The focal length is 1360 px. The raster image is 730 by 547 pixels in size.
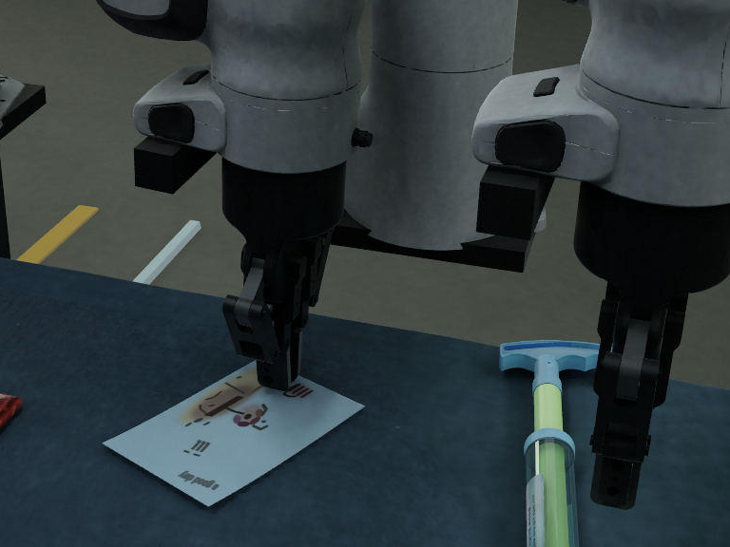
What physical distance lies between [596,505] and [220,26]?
353 millimetres

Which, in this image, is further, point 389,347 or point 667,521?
point 389,347

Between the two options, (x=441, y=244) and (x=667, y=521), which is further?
(x=441, y=244)

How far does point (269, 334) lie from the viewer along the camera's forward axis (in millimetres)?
822

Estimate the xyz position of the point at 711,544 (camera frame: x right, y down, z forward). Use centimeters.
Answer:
(19.6, 15.4, 77.4)

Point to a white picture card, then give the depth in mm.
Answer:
[266,426], 854 mm

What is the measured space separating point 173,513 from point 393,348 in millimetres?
228

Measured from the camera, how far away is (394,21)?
1.00 m

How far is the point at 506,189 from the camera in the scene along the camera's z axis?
60.3cm

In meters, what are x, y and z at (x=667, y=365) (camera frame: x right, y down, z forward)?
(0.142, 0.043, 0.642)

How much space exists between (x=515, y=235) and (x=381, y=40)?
0.44 m

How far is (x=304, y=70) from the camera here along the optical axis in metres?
0.75

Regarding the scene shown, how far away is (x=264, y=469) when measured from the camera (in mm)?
815

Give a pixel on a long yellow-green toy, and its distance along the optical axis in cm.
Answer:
[542, 495], 76.3 cm

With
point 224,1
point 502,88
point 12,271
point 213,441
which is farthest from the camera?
point 12,271

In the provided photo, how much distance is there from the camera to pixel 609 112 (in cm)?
58.2

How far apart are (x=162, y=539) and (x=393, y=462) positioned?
153mm

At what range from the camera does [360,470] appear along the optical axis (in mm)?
822

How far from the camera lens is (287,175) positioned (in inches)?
30.72
